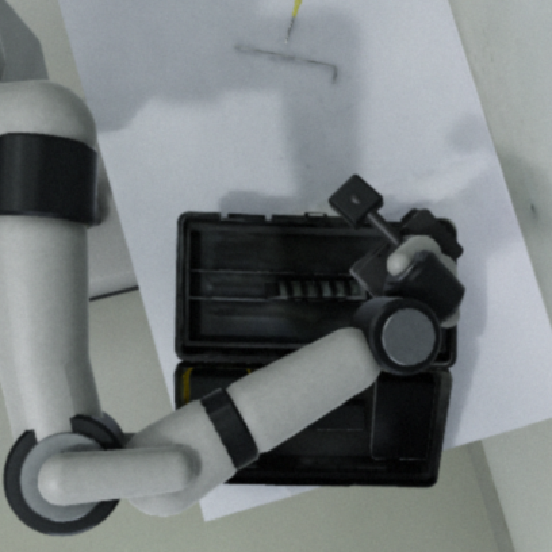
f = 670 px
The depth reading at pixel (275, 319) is 977 millimeters.
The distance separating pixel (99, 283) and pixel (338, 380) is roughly 1162 millimeters.
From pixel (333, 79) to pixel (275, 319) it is 399 millimeters.
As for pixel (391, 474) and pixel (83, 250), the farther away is pixel (391, 474).
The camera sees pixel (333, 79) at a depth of 1065 millimeters.
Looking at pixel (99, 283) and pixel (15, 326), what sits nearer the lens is pixel (15, 326).
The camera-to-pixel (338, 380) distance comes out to 540 millimeters.
